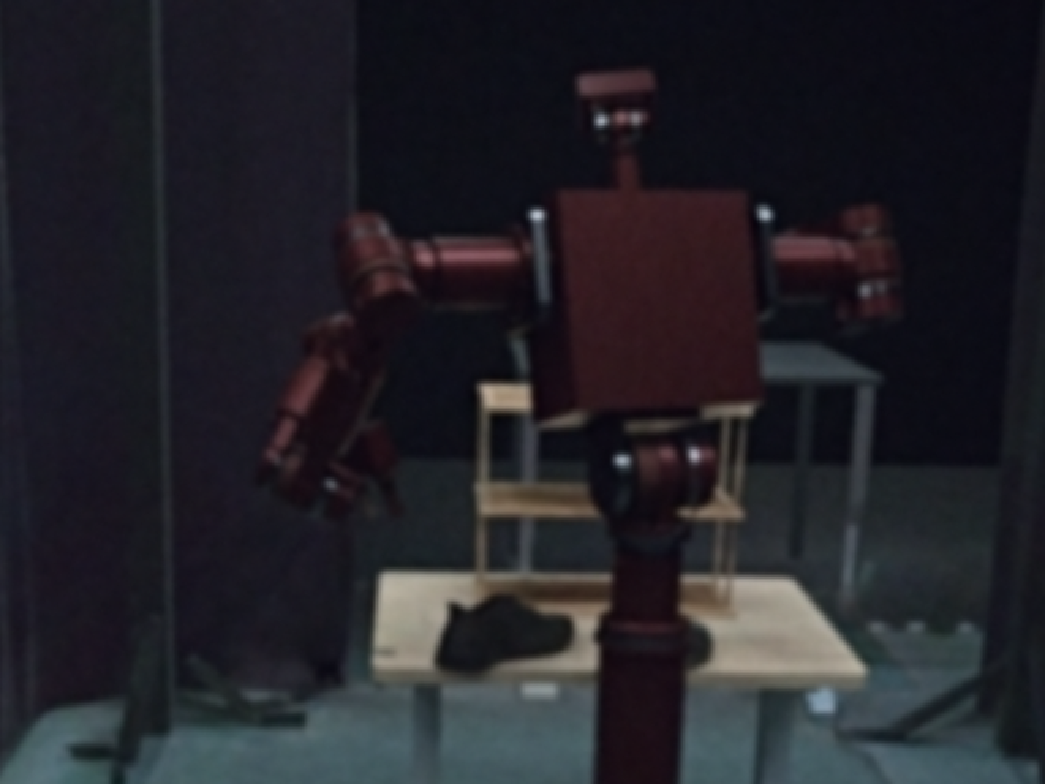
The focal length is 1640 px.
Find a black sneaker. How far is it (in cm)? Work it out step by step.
Position in the image: (522, 639)
Edges: (496, 594), (506, 661)
Apparent size = √((506 - 496)² + (661 - 594)²) = 68 px
Physical size ≈ 11.1 cm
Distance = focal length × physical size / apparent size = 1640 × 11.1 / 68 = 267.7 cm
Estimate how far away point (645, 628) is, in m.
2.326
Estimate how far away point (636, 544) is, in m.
2.308
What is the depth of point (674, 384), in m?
2.250
